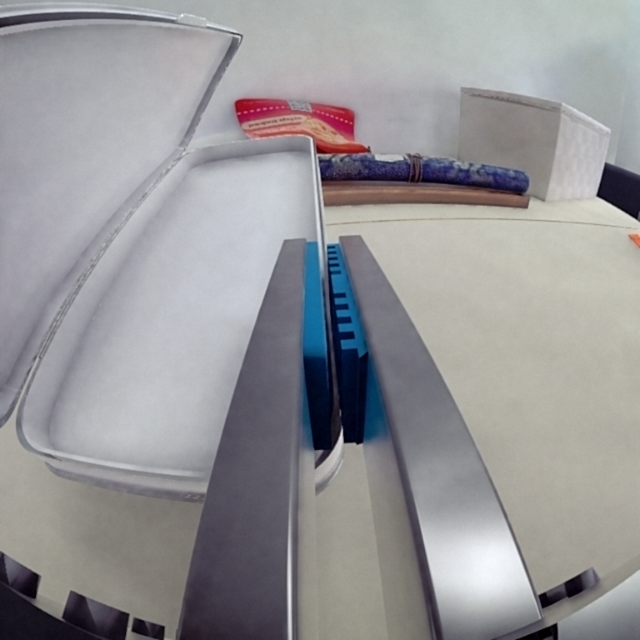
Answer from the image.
Question: Please report the distance between the lens and the blue patterned roll near 348,167.
Answer: About 38.0 cm from the camera.

Question: Please report the distance between the lens and the large white lidded box near 564,137.
Answer: About 37.0 cm from the camera.

Question: Please report the distance between the lens and the spot at pixel 336,238.
Answer: About 30.6 cm from the camera.

Question: Please report the distance between the lens and the spot at pixel 626,318.
Answer: About 19.3 cm from the camera.

Question: Please report the distance between the lens and the spot at pixel 620,194.
Answer: About 66.8 cm from the camera.

Question: Please report the distance between the lens and the spot at pixel 148,82.
Answer: About 7.8 cm from the camera.

